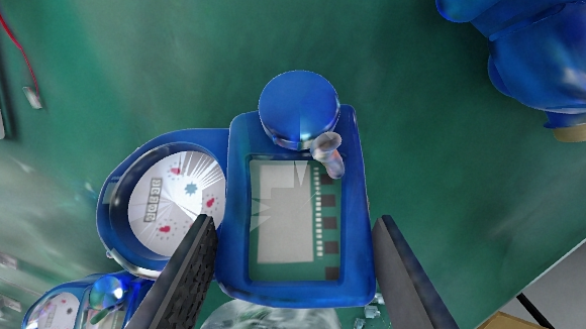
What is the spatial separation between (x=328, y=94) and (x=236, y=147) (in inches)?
2.10

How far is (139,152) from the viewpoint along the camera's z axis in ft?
0.410

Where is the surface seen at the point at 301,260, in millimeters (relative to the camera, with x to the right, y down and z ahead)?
(4, 44, 100)

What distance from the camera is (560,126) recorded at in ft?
0.534

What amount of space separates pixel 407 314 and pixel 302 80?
0.338ft

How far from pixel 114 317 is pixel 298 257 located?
33.1cm

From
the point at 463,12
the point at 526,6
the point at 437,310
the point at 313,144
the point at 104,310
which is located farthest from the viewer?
the point at 104,310

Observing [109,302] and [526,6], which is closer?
[526,6]

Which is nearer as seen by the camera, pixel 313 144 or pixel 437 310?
pixel 437 310

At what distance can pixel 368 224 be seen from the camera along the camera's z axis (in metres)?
0.099

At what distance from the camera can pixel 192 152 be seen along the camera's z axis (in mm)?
136

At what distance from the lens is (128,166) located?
0.402 feet

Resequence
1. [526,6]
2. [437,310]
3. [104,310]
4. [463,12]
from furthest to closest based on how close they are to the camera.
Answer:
[104,310] > [463,12] > [526,6] > [437,310]

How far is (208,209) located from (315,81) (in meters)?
0.094

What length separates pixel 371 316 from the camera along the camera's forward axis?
1.017 feet

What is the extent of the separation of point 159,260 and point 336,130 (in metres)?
0.112

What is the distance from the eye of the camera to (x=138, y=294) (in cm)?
28.7

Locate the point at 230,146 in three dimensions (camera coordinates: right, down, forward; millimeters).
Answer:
(-32, -9, 110)

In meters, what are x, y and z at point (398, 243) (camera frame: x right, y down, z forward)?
(0.040, 0.030, 0.080)

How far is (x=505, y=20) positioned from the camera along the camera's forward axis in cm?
12.4

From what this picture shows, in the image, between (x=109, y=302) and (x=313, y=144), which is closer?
(x=313, y=144)

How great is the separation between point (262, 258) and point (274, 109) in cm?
7.0

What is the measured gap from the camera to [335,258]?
3.91 inches
